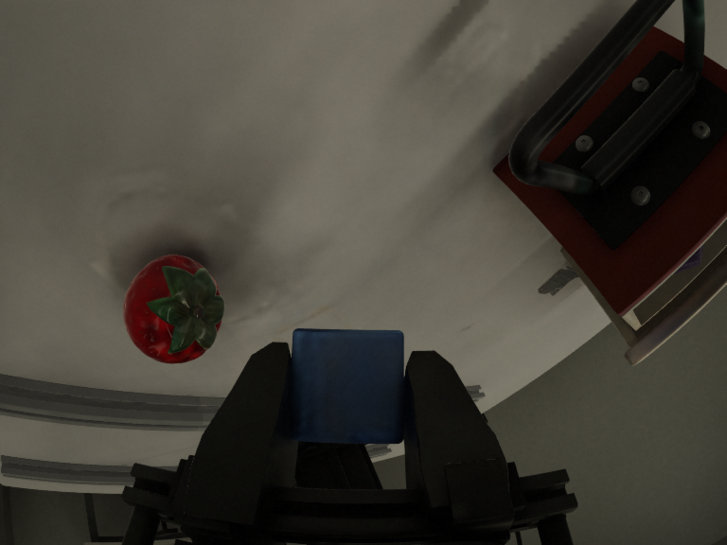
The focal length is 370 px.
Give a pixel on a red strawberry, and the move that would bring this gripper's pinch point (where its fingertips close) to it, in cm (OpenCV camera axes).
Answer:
[155,314], offset (-6.5, -1.6, 0.6)

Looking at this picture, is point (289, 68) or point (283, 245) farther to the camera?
point (283, 245)

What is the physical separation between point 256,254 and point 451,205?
0.307ft

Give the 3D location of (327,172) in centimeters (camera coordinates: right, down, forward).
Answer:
(-1.4, -3.7, 13.2)

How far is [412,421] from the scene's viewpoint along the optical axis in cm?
8.0

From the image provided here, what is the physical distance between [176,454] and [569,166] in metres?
0.412

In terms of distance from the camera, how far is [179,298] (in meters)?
0.113

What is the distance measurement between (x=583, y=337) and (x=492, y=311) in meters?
0.422

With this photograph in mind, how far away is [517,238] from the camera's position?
0.716 feet

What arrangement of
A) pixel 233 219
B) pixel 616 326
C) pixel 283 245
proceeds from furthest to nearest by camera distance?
pixel 616 326 → pixel 283 245 → pixel 233 219

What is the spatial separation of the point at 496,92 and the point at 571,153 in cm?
4.1

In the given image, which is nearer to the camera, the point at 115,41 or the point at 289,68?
the point at 115,41

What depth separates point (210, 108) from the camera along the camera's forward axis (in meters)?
0.096

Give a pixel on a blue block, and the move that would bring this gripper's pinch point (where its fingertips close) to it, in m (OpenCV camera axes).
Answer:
(354,409), offset (0.002, 0.004, -0.015)

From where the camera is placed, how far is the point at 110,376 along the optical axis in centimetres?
17.7

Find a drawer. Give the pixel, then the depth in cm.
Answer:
[646,175], 10.6 cm

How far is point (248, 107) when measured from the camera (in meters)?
0.101

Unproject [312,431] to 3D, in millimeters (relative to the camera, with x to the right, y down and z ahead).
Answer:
(-13, 40, 85)

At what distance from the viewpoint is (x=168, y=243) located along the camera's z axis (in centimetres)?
12.8

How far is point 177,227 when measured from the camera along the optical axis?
124 millimetres
